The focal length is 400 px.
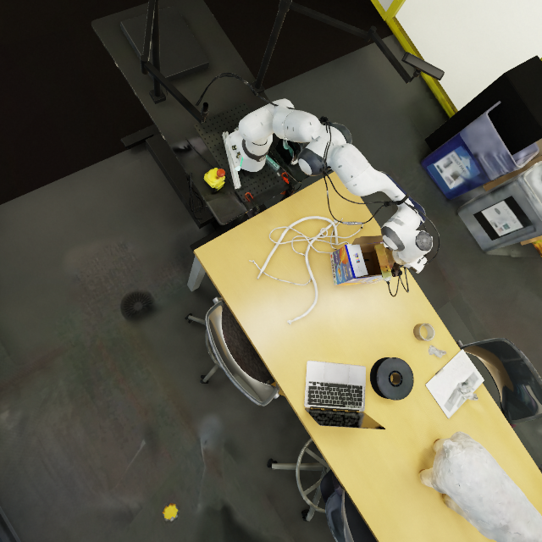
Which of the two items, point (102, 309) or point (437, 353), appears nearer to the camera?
point (437, 353)

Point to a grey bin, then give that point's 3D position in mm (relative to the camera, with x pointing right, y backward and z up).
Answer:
(516, 202), at (1792, -2890, 498)

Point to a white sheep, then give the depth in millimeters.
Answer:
(454, 469), 1567 millimeters

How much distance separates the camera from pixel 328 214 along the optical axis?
2054 millimetres

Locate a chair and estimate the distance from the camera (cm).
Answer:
(500, 365), 206.0 cm

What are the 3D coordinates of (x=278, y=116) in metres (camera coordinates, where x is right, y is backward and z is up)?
(0.027, -1.465, 0.573)

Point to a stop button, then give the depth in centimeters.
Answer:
[218, 182], 185.0 centimeters

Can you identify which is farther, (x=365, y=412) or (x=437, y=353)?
(x=437, y=353)

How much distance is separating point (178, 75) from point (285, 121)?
85.7 cm

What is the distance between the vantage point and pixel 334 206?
207.4cm

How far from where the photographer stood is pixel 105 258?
2.681 meters

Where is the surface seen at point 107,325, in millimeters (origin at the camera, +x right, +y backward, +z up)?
(-1073, -2602, -360)

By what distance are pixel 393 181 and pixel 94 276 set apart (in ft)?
6.782

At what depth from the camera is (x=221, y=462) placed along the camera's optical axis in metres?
2.607

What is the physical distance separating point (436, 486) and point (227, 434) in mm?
1416

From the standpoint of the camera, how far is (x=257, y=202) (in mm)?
1948

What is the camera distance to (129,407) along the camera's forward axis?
253.8cm

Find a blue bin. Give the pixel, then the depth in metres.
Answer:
[465, 165], 3.111 metres

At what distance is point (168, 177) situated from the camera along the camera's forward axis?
8.933 feet

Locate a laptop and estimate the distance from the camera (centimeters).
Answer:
(341, 379), 188.4 centimeters

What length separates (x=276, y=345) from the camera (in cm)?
184.9

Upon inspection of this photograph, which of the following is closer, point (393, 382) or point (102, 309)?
point (393, 382)

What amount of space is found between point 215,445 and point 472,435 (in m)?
1.551
